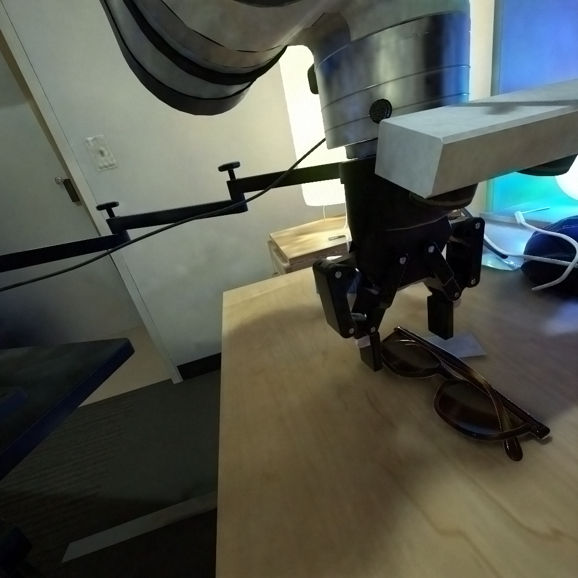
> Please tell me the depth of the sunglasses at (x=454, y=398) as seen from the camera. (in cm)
21.8 cm
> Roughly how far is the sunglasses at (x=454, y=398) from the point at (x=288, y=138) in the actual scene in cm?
129.2 cm
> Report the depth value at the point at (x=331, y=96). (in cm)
17.0 cm
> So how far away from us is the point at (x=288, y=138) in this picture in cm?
126.8 cm
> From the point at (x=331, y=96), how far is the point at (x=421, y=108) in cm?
5.2 cm
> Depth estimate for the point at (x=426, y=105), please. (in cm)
15.1 cm
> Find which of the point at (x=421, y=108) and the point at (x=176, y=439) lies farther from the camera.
the point at (x=176, y=439)
